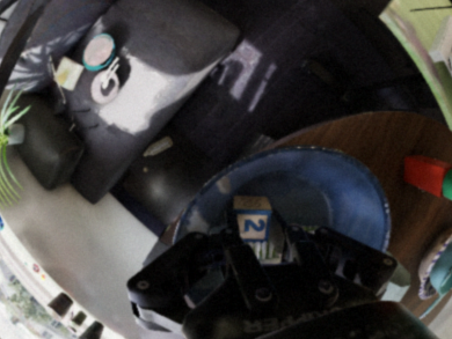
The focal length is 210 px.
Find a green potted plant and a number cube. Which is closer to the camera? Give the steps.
Green potted plant: pixel (16, 137), depth: about 66.1 cm
Number cube: pixel (252, 228), depth: about 15.9 cm
Depths: 15.9 < 66.1
Closer to the camera: number cube
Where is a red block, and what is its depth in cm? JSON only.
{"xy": [429, 181], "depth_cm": 12.8}
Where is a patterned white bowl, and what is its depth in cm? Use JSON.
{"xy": [432, 251], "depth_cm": 17.2}
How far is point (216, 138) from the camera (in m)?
1.244
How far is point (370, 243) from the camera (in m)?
0.140
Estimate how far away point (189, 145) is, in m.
1.268
